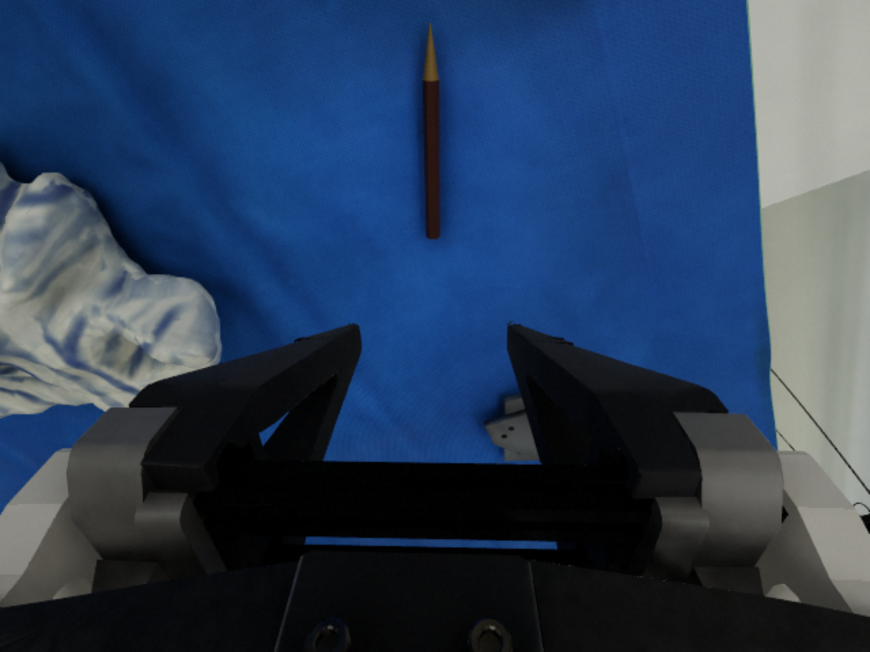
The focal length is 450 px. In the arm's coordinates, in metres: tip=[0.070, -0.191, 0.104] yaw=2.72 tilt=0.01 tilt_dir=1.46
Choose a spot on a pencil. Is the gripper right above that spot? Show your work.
Pencil: at (432, 198)
Spot straight below the gripper: (438, 234)
Offset right in the image ≈ -0.003 m
Offset up in the image ≈ 0.022 m
Image right, in the arm's axes = (cos(yaw), sin(yaw)) = (cos(2.72), sin(2.72)) = (-0.912, 0.409)
Image up, in the arm's axes = (-sin(yaw), cos(yaw)) = (-0.409, -0.912)
Move = offset right × image right + offset up × image up = -0.003 × (-0.912, 0.409) + 0.022 × (-0.409, -0.912) = (-0.006, -0.021) m
Goal = tip + move = (0.070, -0.191) + (-0.006, -0.021) = (0.064, -0.212) m
Distance to move = √((-0.006)² + (-0.021)²) = 0.022 m
Lined up (within 0.02 m)? 0.022 ≥ 0.02, so no
